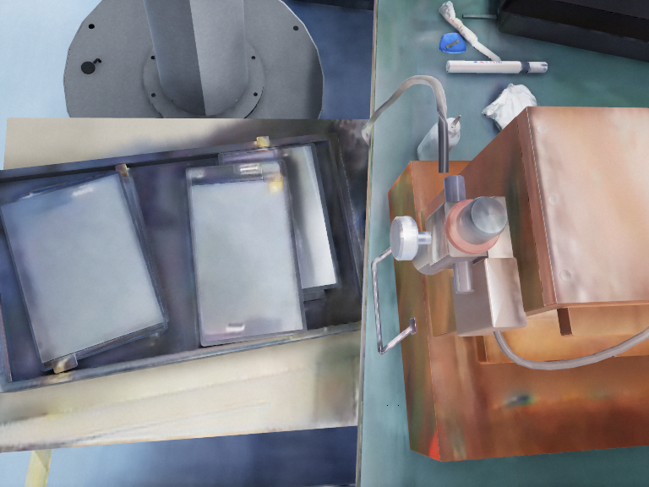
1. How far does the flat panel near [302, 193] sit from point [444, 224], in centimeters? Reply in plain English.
Somewhere around 48.9 centimetres.
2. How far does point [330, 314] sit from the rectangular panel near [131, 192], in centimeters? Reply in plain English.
Somewhere around 35.4 centimetres.
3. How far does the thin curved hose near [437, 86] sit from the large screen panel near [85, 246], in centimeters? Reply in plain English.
Somewhere around 57.6 centimetres.
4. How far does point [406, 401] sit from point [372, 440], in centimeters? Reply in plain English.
Somewhere around 6.1 centimetres.
